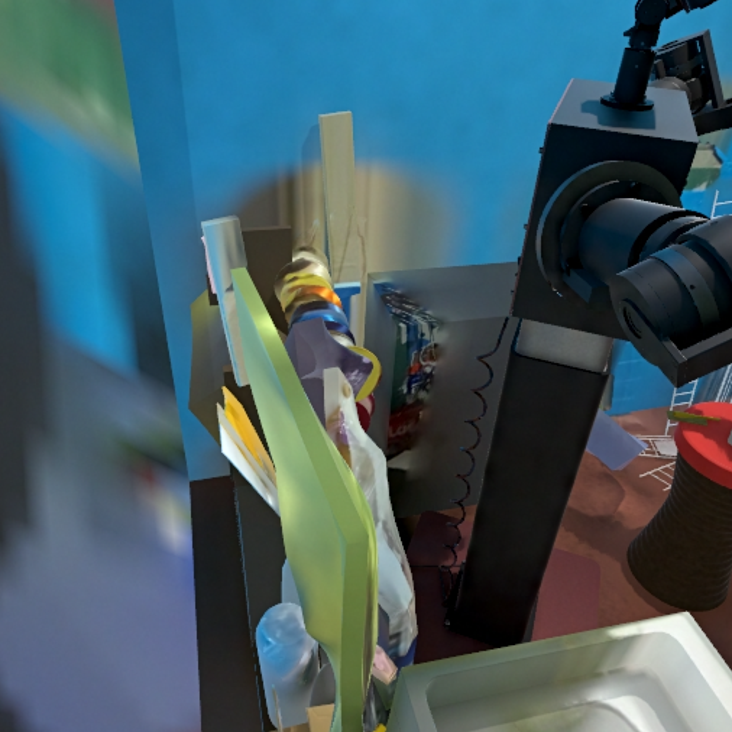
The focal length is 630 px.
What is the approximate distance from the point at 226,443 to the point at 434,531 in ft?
2.99

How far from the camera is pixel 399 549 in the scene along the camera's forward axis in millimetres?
969

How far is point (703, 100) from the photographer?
1.15 meters

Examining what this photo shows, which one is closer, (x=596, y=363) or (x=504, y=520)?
(x=596, y=363)

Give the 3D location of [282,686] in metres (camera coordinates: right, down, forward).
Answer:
(-0.118, 0.455, 0.903)

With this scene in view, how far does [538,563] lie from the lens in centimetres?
124.6

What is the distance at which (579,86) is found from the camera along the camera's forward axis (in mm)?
942

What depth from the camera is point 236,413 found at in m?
0.96

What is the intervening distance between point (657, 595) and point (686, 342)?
1307 mm

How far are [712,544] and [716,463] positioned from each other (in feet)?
0.85

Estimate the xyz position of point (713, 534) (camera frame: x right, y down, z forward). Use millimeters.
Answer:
(788, 382, 1437)

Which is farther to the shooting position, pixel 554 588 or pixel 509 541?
pixel 554 588

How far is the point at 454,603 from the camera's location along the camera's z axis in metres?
1.47

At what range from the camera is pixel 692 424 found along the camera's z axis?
1.41m

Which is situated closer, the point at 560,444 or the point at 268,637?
the point at 268,637

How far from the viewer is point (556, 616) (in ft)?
4.83

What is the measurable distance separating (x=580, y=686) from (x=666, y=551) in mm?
1263
